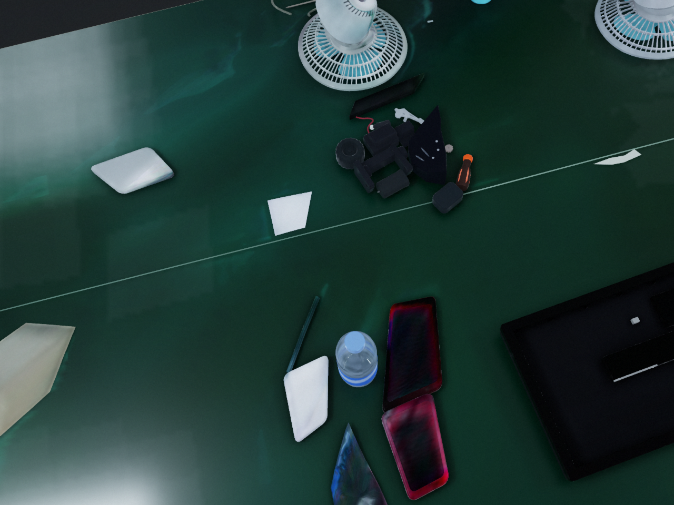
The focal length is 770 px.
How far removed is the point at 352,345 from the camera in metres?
1.18

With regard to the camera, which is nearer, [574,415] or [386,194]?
[574,415]

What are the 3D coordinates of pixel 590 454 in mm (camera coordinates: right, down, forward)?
(422, 337, 1277)

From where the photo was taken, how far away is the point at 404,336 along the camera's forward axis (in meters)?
1.37

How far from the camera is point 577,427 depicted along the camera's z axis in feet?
4.25

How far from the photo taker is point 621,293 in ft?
4.47

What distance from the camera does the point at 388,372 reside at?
134.9 cm

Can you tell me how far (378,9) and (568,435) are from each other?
3.095 ft

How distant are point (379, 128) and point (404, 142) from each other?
0.06 metres

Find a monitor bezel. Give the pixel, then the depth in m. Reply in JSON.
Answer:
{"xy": [639, 279], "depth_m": 1.355}

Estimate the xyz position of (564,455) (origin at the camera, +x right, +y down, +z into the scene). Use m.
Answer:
(0.372, 0.331, 1.251)

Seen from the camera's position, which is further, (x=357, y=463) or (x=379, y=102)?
(x=379, y=102)

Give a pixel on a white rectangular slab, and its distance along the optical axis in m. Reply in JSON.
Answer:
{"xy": [306, 380], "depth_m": 1.348}

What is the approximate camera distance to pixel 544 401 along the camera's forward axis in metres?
1.28

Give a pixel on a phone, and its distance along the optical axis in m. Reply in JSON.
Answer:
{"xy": [405, 348], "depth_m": 1.363}

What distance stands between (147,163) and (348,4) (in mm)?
504

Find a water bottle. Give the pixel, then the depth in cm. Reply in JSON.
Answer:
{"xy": [362, 370], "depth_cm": 123.5}

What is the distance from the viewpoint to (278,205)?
4.915 feet

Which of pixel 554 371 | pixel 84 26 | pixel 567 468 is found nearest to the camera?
pixel 567 468

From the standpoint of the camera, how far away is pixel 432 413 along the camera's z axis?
1311 mm

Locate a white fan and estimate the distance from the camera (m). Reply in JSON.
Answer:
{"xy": [639, 22], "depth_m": 1.540}

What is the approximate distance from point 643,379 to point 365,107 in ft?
2.41
